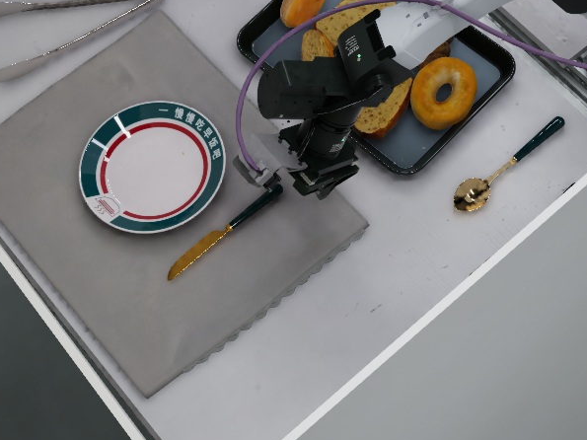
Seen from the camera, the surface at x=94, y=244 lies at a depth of 1.80 metres.
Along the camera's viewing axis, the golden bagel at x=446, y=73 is 1.81 metres out.
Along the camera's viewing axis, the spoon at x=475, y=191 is 1.78 metres out.
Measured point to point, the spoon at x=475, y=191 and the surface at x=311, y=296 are 0.26 metres apart.
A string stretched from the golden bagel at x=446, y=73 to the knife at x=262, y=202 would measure 0.30 metres.
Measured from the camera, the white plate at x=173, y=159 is 1.83 metres away.
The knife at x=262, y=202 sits 1.79 metres from the camera.
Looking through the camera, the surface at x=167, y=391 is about 1.71 metres away.
